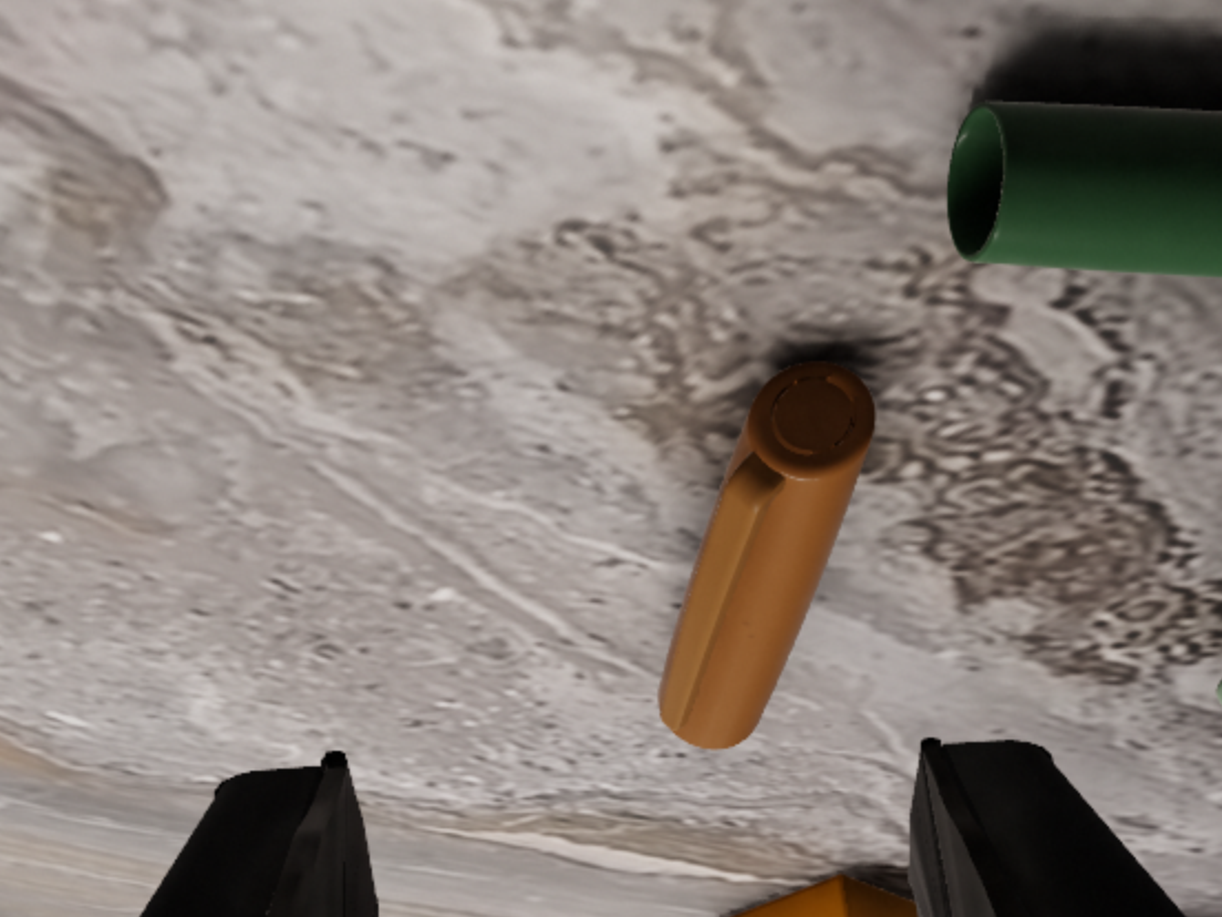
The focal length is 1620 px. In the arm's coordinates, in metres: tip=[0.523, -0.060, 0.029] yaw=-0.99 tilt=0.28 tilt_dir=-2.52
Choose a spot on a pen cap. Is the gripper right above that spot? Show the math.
Pen cap: at (817, 439)
Going straight down, the gripper lands at: (584, 190)
Gap right in the image ≈ 0.020 m
Gap up in the image ≈ -0.025 m
Image right, in the arm's axes = (cos(yaw), sin(yaw)) = (cos(-0.99), sin(-0.99)) = (0.549, -0.836)
Image up, in the arm's axes = (-sin(yaw), cos(yaw)) = (0.836, 0.549)
Move = gap right × image right + gap up × image up = 0.020 × (0.549, -0.836) + (-0.025) × (0.836, 0.549) = (-0.010, -0.030) m
Goal = tip + move = (0.523, -0.060) + (-0.010, -0.030) = (0.513, -0.090) m
Length of the move = √((-0.010)² + (-0.030)²) = 0.032 m
Lined up (within 0.02 m)? 0.032 ≥ 0.02, so no
